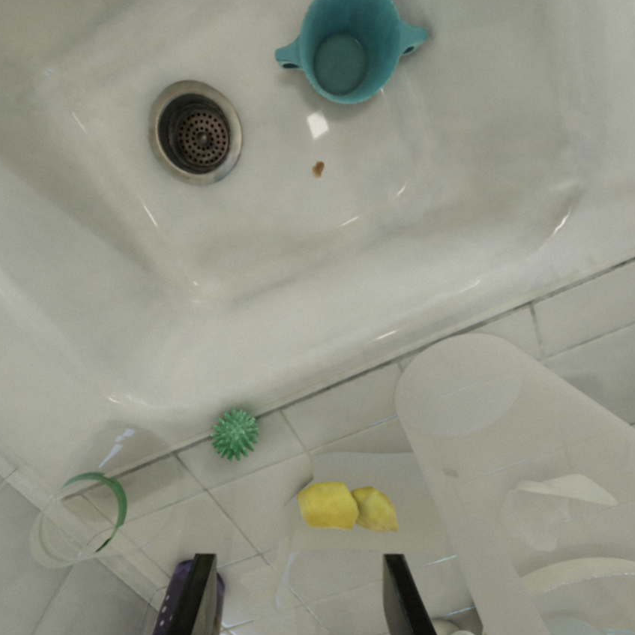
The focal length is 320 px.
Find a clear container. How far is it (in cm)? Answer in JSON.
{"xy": [130, 472], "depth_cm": 30.2}
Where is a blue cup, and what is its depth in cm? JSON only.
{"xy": [352, 58], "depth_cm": 35.9}
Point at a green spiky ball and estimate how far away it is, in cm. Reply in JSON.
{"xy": [229, 433], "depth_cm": 25.9}
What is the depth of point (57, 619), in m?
0.284
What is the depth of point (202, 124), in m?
0.426
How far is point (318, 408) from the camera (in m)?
0.285
